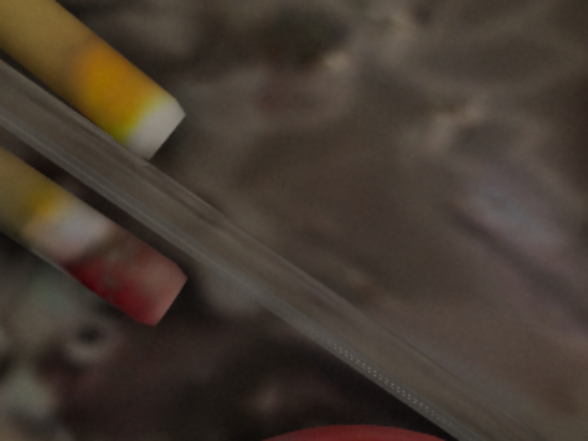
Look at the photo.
Distance of pixel (276, 206) relative to the yellow thread spool @ (4, 9) (cm)? No need to be exact. Tell me briefly.

About 3 centimetres.

Tell me the distance from the viewpoint to the yellow thread spool @ (4, 9). (Unit: cm) No need to be exact. Answer in a sentence.

The depth is 11 centimetres.

I need to know: is pixel (491, 279) over 8 centimetres from the camera? (Y/N)

Y

Using depth, how far is pixel (173, 63) from pixel (518, 121) (cm)? No need to be exact. Answer in a sentence.

They're about 3 centimetres apart.

Camera distance of pixel (276, 206) (cm)? No need to be exact. Answer in a sentence.

I'd estimate 12 centimetres.

Pixel (472, 126) is how far from the camera (cm)? No need to be exact. Tell me briefly.

Estimated at 12 centimetres.

